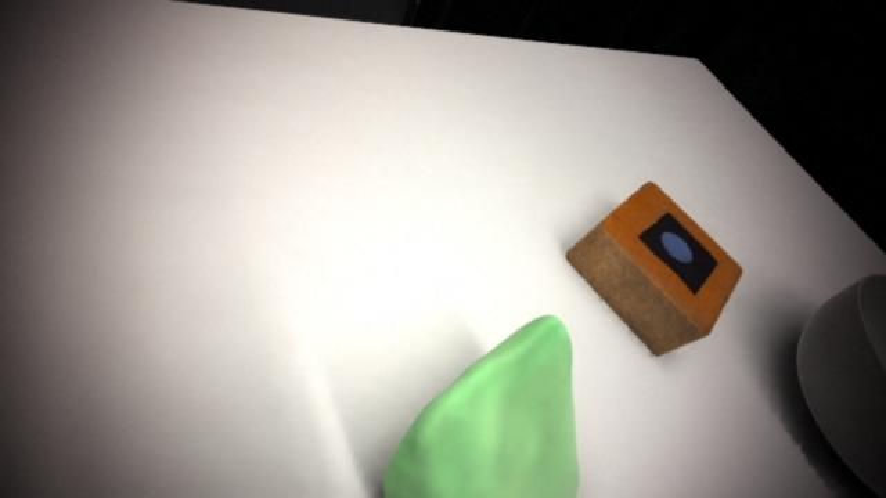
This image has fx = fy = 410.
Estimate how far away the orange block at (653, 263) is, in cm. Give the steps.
Actual size ≈ 8.9 cm
Edge pixels: (607, 214), (712, 327)
Size in pixels = sqrt((712 - 607)^2 + (327 - 214)^2) = 154 px
Depth = focal length * actual size / size in pixels = 410 * 8.9 / 154 = 23.7 cm
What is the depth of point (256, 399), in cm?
17.0
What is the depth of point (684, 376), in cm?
26.6
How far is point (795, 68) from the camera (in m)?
0.690
